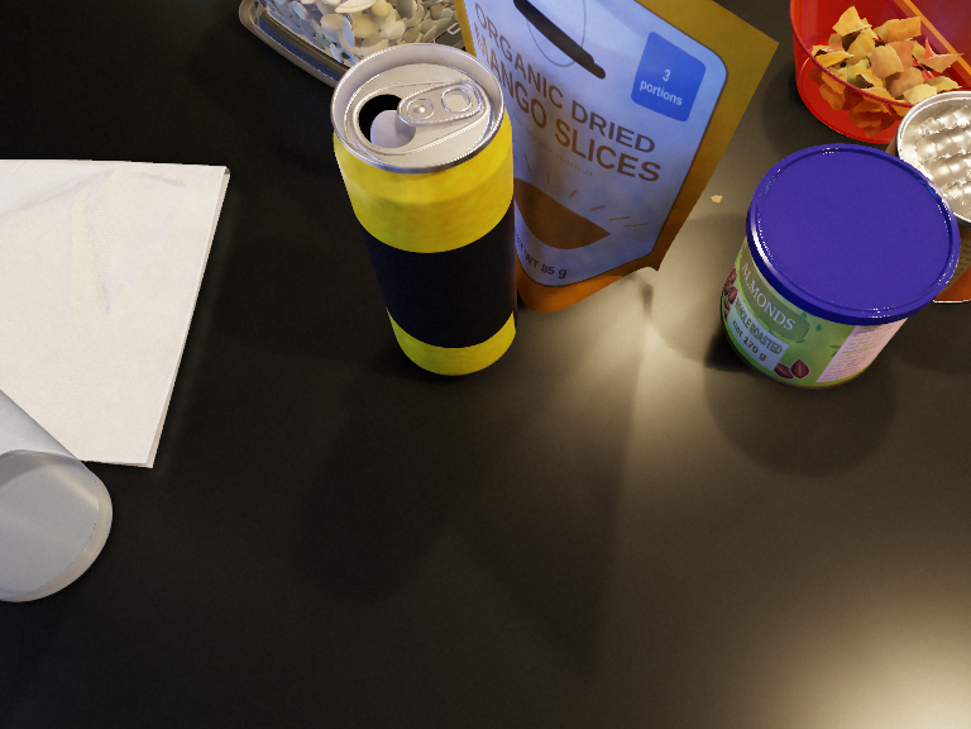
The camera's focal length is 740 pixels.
Width of the soda can at pixel (444, 290) please. No need to be exact. Don't use digits. five centimetres
